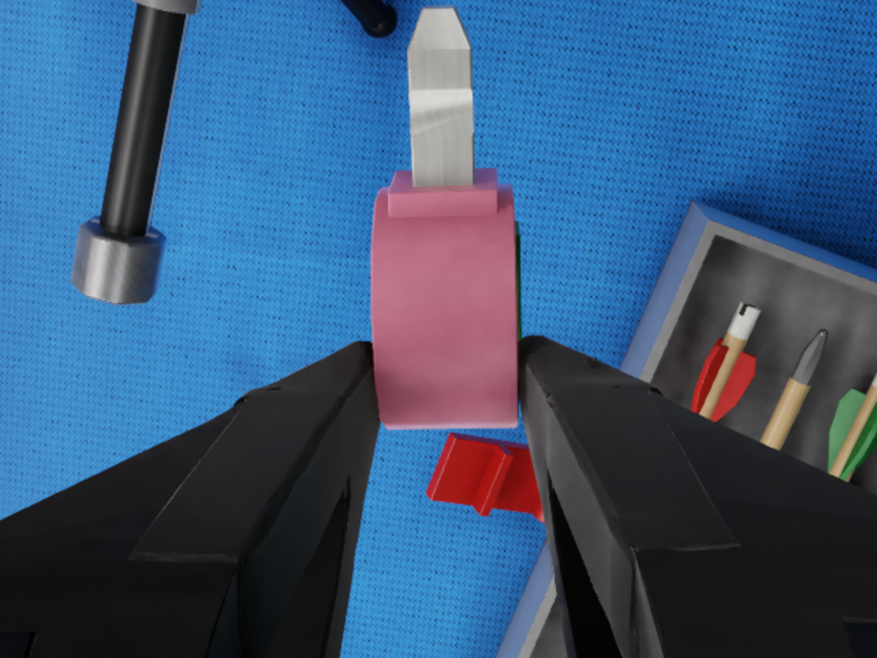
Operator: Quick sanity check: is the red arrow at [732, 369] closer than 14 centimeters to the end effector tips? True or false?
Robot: False.
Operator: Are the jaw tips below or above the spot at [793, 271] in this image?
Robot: Below.
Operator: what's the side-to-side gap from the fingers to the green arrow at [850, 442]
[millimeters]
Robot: Right: 146 millimeters.
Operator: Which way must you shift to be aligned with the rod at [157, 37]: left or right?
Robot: Left.
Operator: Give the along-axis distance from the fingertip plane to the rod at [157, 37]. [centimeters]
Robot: ~22.2 centimeters.
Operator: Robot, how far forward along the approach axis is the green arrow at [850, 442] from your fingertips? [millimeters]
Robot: ~212 millimeters.
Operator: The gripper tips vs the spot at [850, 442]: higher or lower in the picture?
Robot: Higher.
